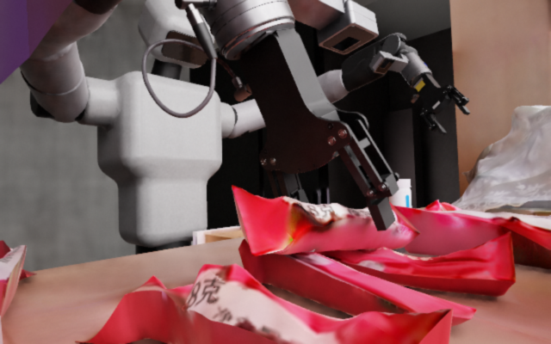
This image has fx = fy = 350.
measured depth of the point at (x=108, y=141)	772 millimeters
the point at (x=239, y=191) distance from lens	229 millimeters
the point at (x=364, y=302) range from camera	183 millimeters
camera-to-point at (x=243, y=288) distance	138 millimeters
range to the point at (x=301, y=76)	238 millimeters
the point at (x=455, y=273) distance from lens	230 millimeters
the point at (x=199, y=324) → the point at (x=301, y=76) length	167 millimeters
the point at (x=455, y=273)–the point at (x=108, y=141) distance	740 millimeters
